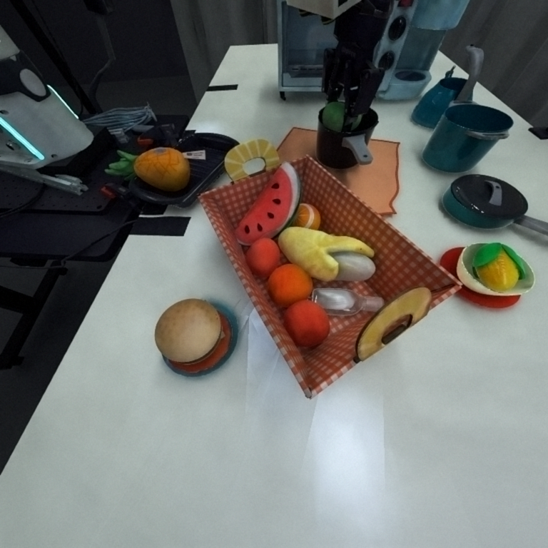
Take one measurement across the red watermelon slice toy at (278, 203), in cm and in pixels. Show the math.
Actual size ≈ 12.1 cm
Opposite edges: (248, 246), (298, 176)
Apparent size = sqrt((298 - 248)^2 + (246 - 176)^2) = 86 px
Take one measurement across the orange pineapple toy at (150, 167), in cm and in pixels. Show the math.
Actual size ≈ 15.0 cm
Opposite edges: (110, 164), (189, 171)
Apparent size = sqrt((189 - 110)^2 + (171 - 164)^2) = 79 px
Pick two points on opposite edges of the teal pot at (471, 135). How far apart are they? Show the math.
Actual size ≈ 10.7 cm
Opposite edges: (438, 123), (488, 151)
Apparent size = sqrt((488 - 438)^2 + (151 - 123)^2) = 57 px
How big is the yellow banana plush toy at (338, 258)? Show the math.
Actual size ≈ 12.5 cm
Opposite edges: (279, 247), (375, 266)
Apparent size = sqrt((375 - 279)^2 + (266 - 247)^2) = 98 px
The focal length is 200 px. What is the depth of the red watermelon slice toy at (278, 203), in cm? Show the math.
Distance = focal length * actual size / apparent size = 200 * 12.1 / 86 = 28.1 cm
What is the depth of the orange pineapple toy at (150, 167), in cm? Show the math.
Distance = focal length * actual size / apparent size = 200 * 15.0 / 79 = 38.0 cm
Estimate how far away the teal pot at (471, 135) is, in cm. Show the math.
Distance = focal length * actual size / apparent size = 200 * 10.7 / 57 = 37.5 cm
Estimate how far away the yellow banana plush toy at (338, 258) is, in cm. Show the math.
Distance = focal length * actual size / apparent size = 200 * 12.5 / 98 = 25.5 cm
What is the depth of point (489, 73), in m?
0.868
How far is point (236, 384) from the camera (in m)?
0.237
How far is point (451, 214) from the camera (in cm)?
34.9
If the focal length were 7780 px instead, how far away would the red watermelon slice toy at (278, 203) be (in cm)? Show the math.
Distance = focal length * actual size / apparent size = 7780 * 12.1 / 86 = 1094.6 cm
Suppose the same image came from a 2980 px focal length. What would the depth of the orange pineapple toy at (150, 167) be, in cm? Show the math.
Distance = focal length * actual size / apparent size = 2980 * 15.0 / 79 = 565.8 cm
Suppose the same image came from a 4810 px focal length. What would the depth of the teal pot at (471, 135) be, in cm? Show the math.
Distance = focal length * actual size / apparent size = 4810 * 10.7 / 57 = 902.9 cm
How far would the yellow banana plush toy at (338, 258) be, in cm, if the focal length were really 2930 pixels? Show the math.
Distance = focal length * actual size / apparent size = 2930 * 12.5 / 98 = 373.7 cm
